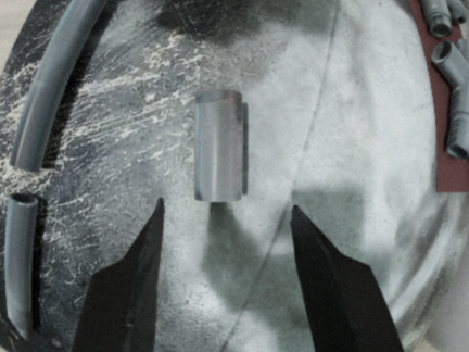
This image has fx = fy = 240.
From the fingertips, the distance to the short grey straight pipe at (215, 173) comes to 3 centimetres.
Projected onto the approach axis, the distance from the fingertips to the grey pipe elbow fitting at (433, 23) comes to 10 centimetres.
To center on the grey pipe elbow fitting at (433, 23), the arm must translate right.
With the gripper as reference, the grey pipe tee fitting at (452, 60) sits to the right.
